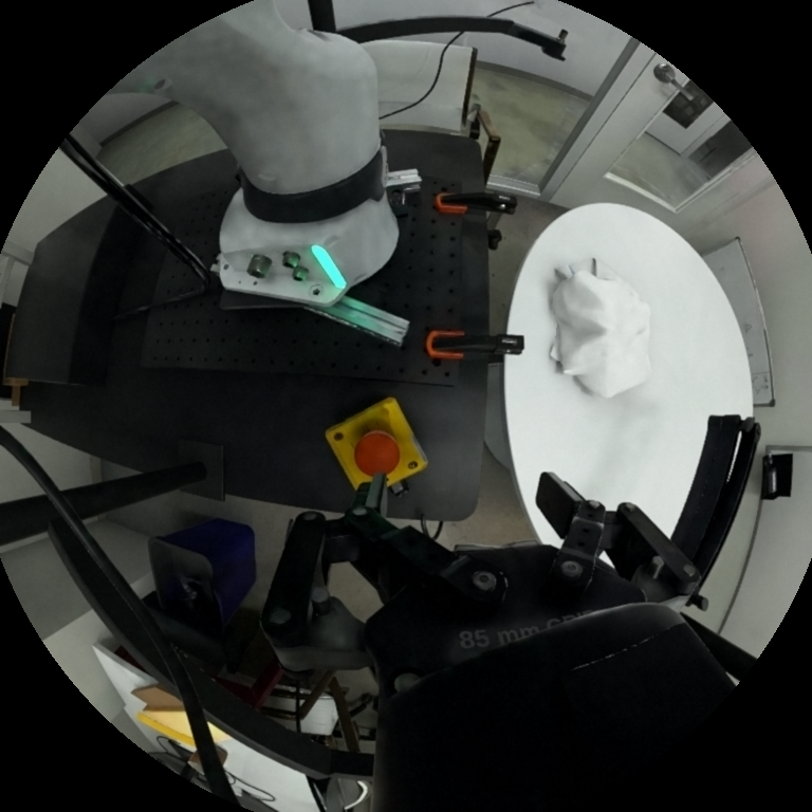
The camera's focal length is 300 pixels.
Is the arm lined up on the emergency stop button near (x=366, y=449), give or take 3 centimetres? Write 1 for yes and 0 for no.
0
Is the arm lined up on pixel (x=469, y=384), give or take 3 centimetres? Write 1 for yes and 0 for no.
0
Tell me how much farther the gripper must advance to line up with the white cloth near (x=615, y=315).
about 21.1 centimetres
Is pixel (x=333, y=353) on the gripper's right or left side?
left
Exercise: find the lateral displacement from the fingertips to the white cloth near (x=615, y=315).
27.0 centimetres to the right
Should the gripper go up or down in the onboard camera view so it's aimed squarely at pixel (x=183, y=350)?
up
Is pixel (x=183, y=350) on the left or right of the gripper as seen in the photo?
left
